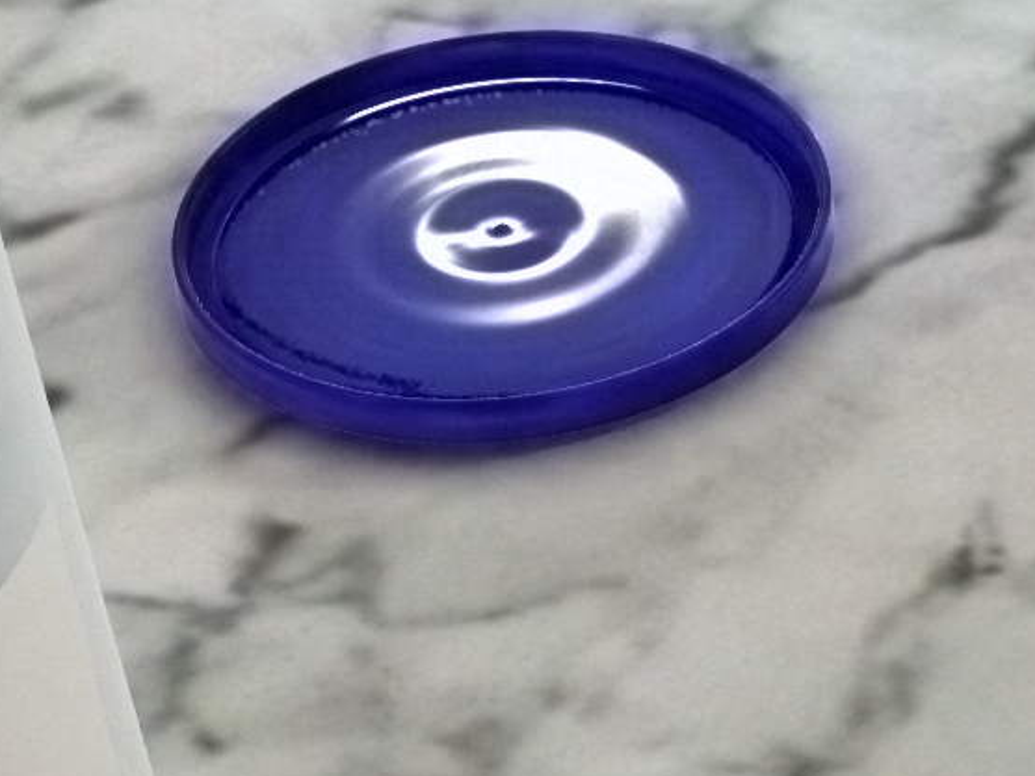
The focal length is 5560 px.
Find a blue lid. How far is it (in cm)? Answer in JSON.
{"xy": [668, 242], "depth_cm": 72.9}
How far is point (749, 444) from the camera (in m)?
0.699
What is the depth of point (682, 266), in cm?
72.4
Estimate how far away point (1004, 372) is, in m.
0.705
